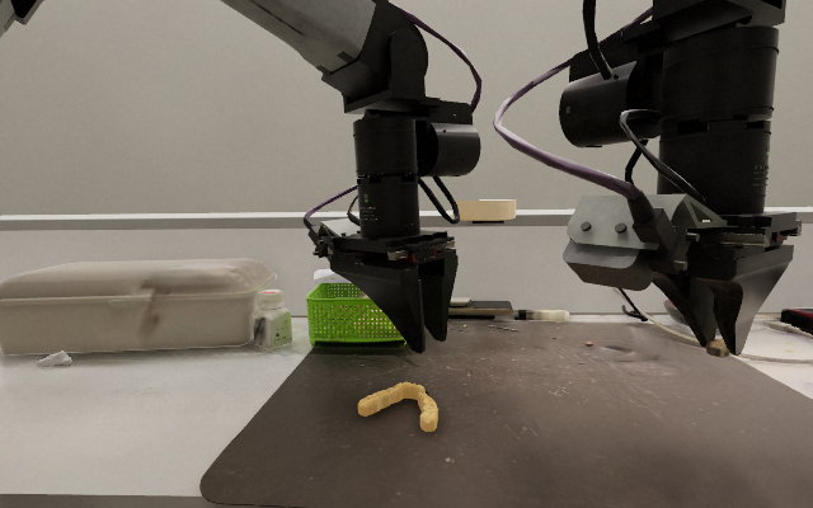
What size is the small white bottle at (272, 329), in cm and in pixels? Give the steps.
Actual span: about 4.9 cm
Opposite edges: (270, 308), (274, 347)
Span in pixels = sqrt((274 - 270)^2 + (347 - 308)^2) = 39 px
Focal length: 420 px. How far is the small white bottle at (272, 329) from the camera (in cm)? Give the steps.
Distance = focal length * actual span / span in pixels = 420 * 4.9 / 39 = 52.8 cm
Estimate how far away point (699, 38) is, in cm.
24.3
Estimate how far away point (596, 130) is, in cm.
31.5
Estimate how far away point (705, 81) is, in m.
0.243
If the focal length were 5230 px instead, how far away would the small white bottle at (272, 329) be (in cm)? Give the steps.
Distance = focal length * actual span / span in pixels = 5230 * 4.9 / 39 = 657.1 cm
